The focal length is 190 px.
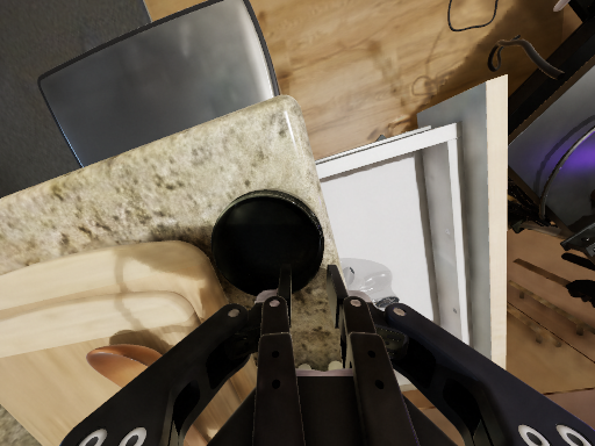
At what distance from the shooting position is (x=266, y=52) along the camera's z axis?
1.041 ft

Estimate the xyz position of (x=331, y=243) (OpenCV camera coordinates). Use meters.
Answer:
(0.034, 0.020, 0.191)

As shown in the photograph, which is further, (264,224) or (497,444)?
(264,224)

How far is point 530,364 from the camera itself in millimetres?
421

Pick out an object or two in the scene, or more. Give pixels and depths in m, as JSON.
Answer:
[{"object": "larger wooden board", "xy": [201, 285], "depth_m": 0.187}]

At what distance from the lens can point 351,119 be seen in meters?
0.905

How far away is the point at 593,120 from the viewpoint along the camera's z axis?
0.795 ft

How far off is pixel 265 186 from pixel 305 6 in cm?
106.3

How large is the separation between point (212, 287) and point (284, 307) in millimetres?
128

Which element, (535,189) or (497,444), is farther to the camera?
(535,189)

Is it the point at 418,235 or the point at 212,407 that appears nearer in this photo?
the point at 212,407

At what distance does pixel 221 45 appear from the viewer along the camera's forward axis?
0.312 meters

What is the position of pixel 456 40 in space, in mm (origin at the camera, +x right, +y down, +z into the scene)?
(658, -760, 798)

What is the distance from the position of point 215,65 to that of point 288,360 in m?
0.423

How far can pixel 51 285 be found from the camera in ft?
0.647

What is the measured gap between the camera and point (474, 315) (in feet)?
0.917

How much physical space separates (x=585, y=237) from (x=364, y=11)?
3.409 ft

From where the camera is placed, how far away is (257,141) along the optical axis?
0.162m
